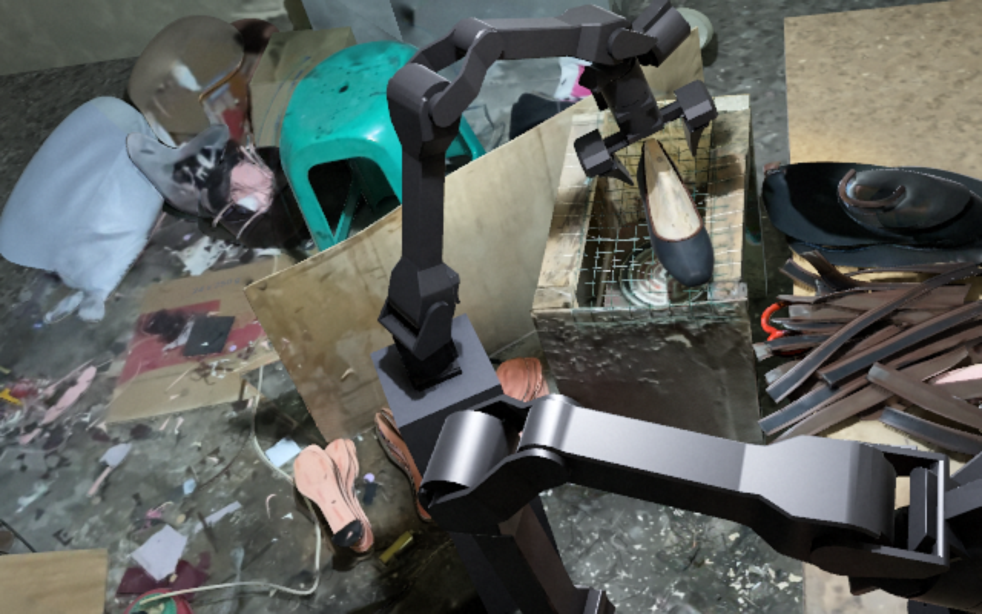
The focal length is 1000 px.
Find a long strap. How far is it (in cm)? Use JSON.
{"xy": [881, 310], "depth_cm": 113.2}
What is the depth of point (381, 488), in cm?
183.7
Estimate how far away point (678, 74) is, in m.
1.754
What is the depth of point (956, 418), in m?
1.036
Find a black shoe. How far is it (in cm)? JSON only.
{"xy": [663, 189], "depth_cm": 136.2}
